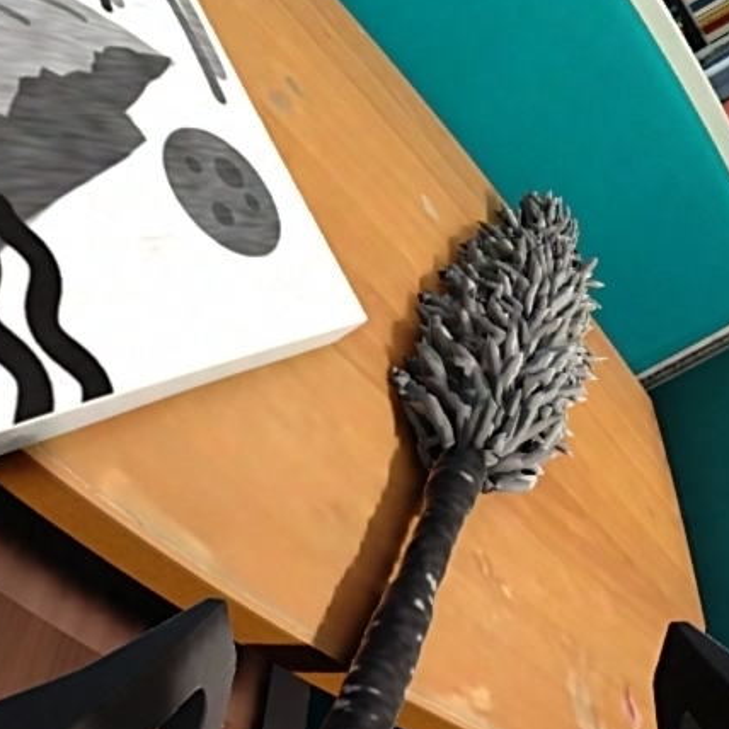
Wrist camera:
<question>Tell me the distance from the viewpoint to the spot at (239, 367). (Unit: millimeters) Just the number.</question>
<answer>262</answer>
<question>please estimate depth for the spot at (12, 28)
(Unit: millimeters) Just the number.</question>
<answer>218</answer>
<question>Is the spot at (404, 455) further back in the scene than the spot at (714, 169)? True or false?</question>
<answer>False</answer>
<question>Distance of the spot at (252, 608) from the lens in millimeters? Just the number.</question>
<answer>225</answer>
